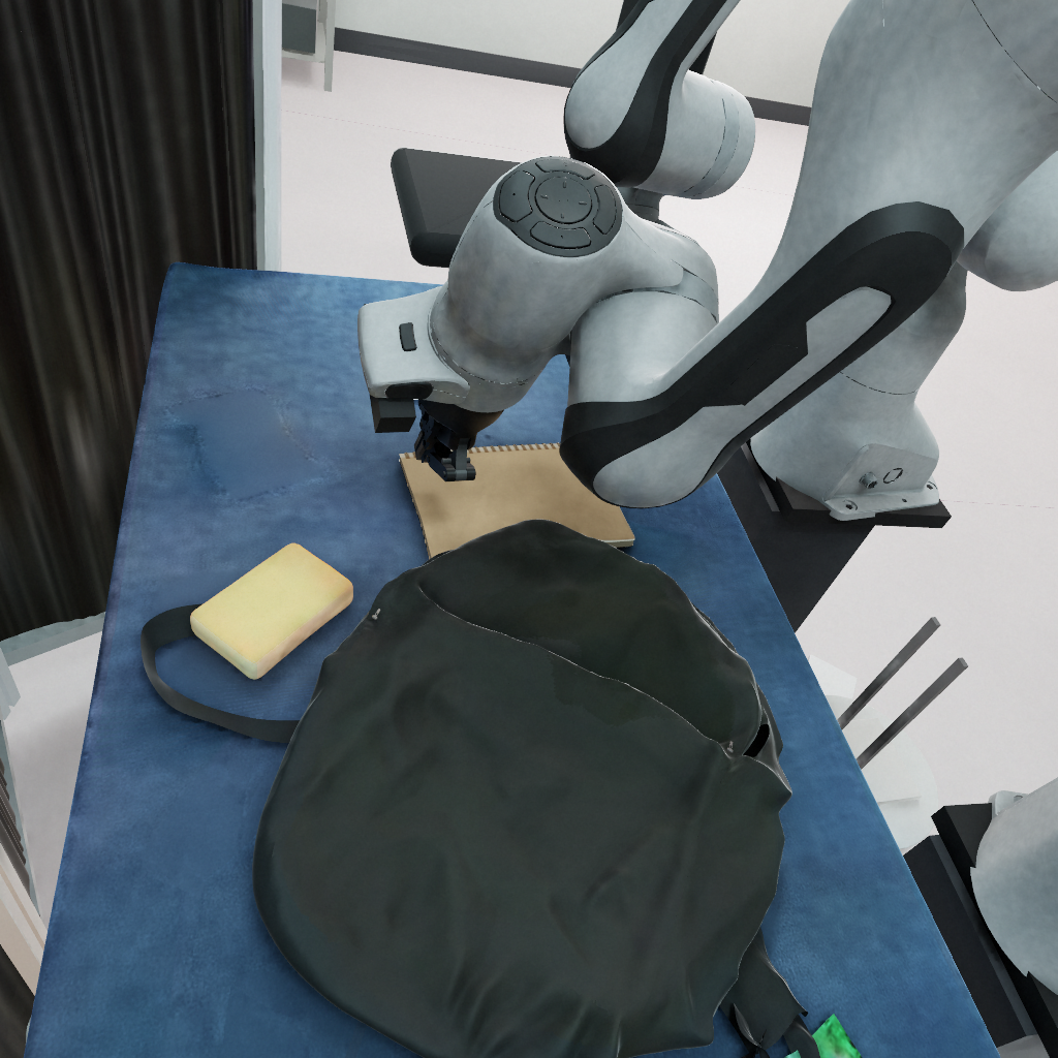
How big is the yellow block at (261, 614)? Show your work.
Actual span ≈ 10.9 cm
Edges: (217, 651), (325, 563)
Apparent span = √((325 - 217)² + (651 - 563)²) = 139 px
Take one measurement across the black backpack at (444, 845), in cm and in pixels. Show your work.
Actual span ≈ 36.4 cm
Edges: (254, 893), (778, 762)
Apparent span = √((778 - 254)² + (893 - 762)²) = 540 px
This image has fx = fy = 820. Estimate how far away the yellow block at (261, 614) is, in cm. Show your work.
Depth = focal length × actual span / apparent span = 820 × 10.9 / 139 = 64.3 cm
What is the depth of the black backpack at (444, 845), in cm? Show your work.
Depth = focal length × actual span / apparent span = 820 × 36.4 / 540 = 55.3 cm
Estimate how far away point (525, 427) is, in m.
0.90
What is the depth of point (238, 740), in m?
0.58
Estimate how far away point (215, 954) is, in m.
0.49
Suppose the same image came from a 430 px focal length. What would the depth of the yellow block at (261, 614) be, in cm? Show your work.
Depth = focal length × actual span / apparent span = 430 × 10.9 / 139 = 33.7 cm
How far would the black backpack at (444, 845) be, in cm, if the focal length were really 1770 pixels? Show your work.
Depth = focal length × actual span / apparent span = 1770 × 36.4 / 540 = 119.3 cm
